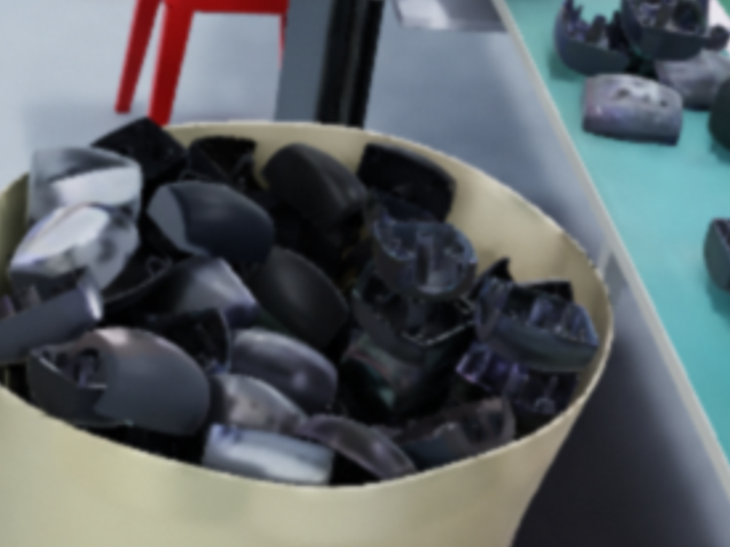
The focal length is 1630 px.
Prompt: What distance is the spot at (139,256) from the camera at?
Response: I'd say 1.84 metres.

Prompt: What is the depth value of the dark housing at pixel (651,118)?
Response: Depth: 1.97 metres.

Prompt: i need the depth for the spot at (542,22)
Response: About 2.22 metres.

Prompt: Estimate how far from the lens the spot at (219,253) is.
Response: It's about 1.81 metres away.

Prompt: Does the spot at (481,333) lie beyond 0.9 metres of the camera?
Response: Yep

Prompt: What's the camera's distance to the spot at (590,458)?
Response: Around 2.56 metres.

